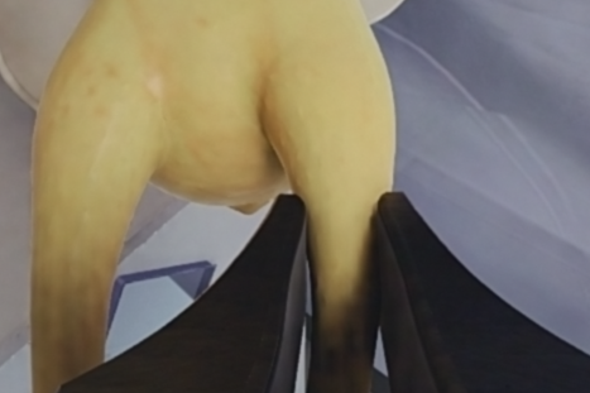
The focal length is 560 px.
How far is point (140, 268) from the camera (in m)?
0.486
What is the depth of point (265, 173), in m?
0.144
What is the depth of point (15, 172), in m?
0.343
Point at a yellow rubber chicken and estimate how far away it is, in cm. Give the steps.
Position in the image: (158, 67)
Edge pixels: (52, 70), (391, 89)
Apparent size = √((391 − 52)² + (89 − 70)²) = 340 px
Physical size ≈ 8.0 cm
Distance from the camera = focal length × physical size / apparent size = 560 × 8.0 / 340 = 13.2 cm
